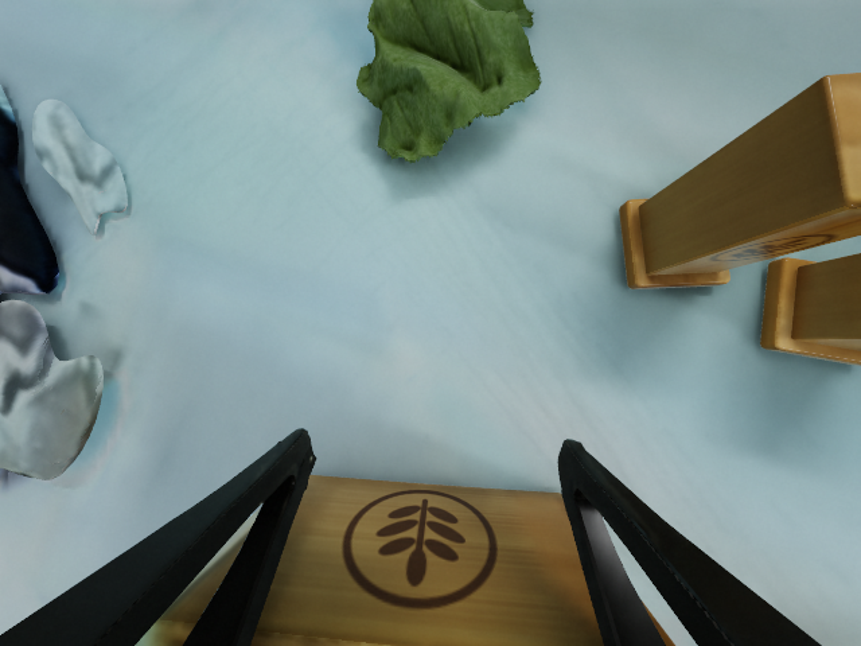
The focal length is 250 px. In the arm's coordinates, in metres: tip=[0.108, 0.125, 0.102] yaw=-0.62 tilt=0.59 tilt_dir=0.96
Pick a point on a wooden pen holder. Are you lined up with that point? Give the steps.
Wooden pen holder: pixel (778, 330)
Where the gripper would land: (437, 403)
Offset right in the image: about 0.192 m
Offset up in the image: about 0.050 m
Image right, in the arm's axes = (cos(yaw), sin(yaw)) = (cos(-0.62), sin(-0.62)) = (0.814, -0.581)
Image up, in the arm's axes = (-sin(yaw), cos(yaw)) = (0.581, 0.814)
Move = offset right * image right + offset up * image up = 0.192 * (0.814, -0.581) + 0.050 * (0.581, 0.814) = (0.185, -0.071) m
New position = tip + move = (0.108, 0.125) + (0.185, -0.071) = (0.293, 0.054) m
Length of the move = sqrt(0.185^2 + (-0.071)^2) = 0.198 m
Lined up (within 0.02 m)? 0.198 >= 0.02, so no
